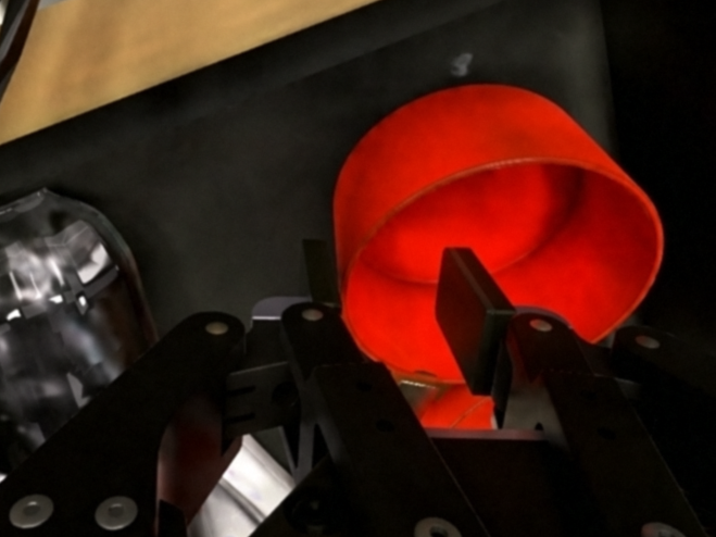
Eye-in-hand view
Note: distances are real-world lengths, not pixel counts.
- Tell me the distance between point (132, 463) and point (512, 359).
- 7.4 centimetres or so.
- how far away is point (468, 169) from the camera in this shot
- Somewhere near 15.8 centimetres.
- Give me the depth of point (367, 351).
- Roughly 20.2 centimetres.
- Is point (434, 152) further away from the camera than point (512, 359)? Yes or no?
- Yes.
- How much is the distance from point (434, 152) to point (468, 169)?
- Roughly 1.3 centimetres.
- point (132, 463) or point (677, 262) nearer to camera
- It looks like point (132, 463) is nearer.
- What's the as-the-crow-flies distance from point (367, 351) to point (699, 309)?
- Roughly 12.8 centimetres.
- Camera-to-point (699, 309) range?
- The camera is 24.9 centimetres from point (699, 309).
